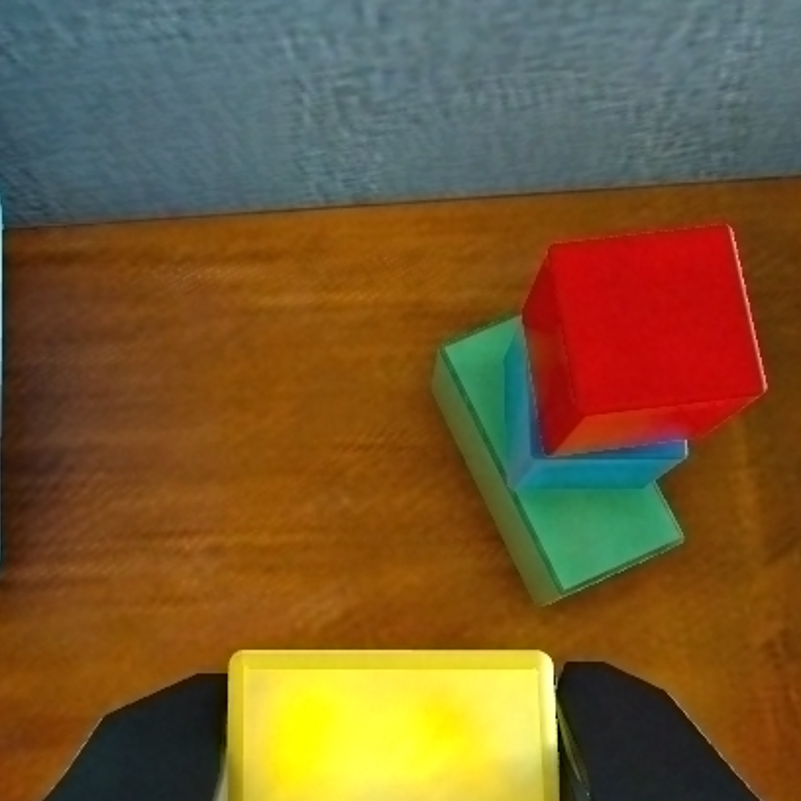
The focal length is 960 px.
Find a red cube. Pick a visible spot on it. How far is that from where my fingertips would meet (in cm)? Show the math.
Where the fingertips would meet: pixel (387, 742), depth ≈ 9.9 cm
Red cube: pixel (619, 383), depth ≈ 14.9 cm
Forward = object depth - fingertip depth = 14.9 - 9.9 = 5.0 cm
Right of the fingertips ≈ 3.8 cm
Down from the fingertips ≈ -4.1 cm
Total distance = √(forward² + right² + down²) = √(5.0² + 3.8² + (-4.1)²) = 7.5 cm
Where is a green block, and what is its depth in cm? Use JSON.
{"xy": [586, 529], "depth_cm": 20.3}
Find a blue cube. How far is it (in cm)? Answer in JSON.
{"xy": [572, 476], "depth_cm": 19.1}
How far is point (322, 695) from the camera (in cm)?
8.4
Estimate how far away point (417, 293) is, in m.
0.247
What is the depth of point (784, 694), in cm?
22.4
